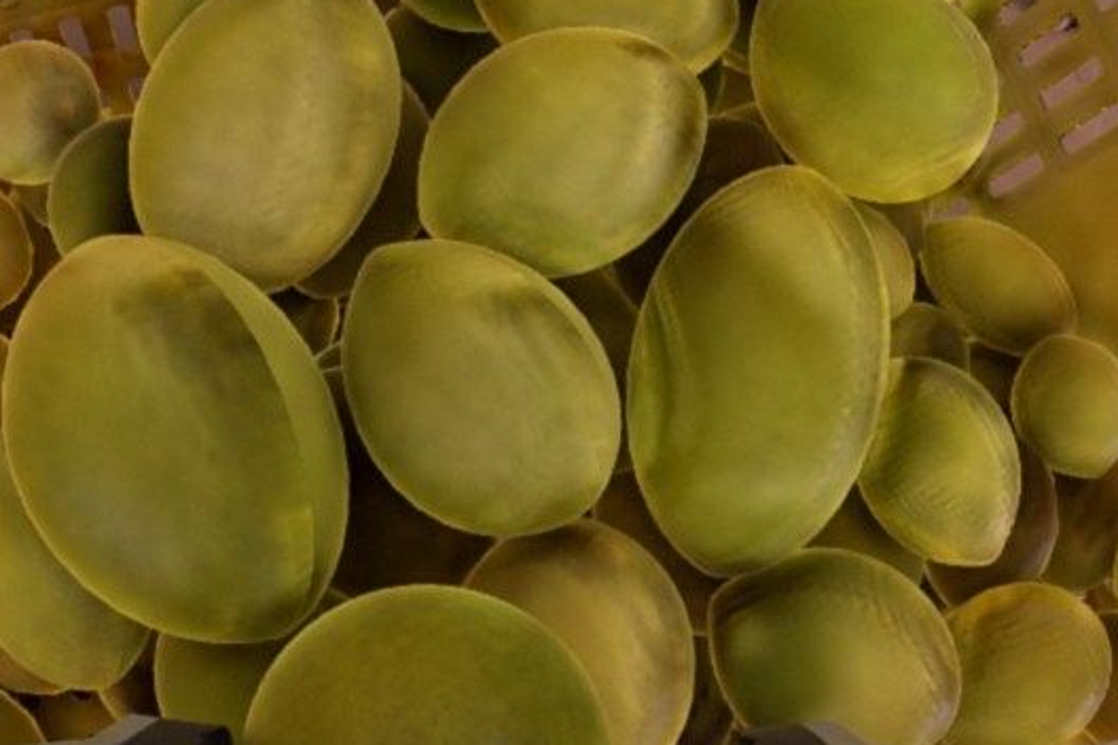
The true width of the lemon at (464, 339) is 46 millimetres.
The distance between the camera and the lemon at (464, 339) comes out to 126 millimetres.
